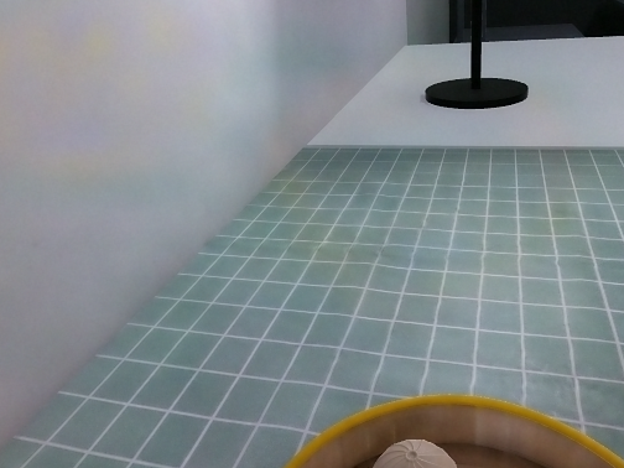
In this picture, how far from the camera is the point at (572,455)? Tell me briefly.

Around 0.307 m.

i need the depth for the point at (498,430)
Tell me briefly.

Roughly 0.334 m from the viewpoint.

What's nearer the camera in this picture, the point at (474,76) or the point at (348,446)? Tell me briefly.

The point at (348,446) sits closer.

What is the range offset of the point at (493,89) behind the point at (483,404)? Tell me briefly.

Approximately 0.871 m.

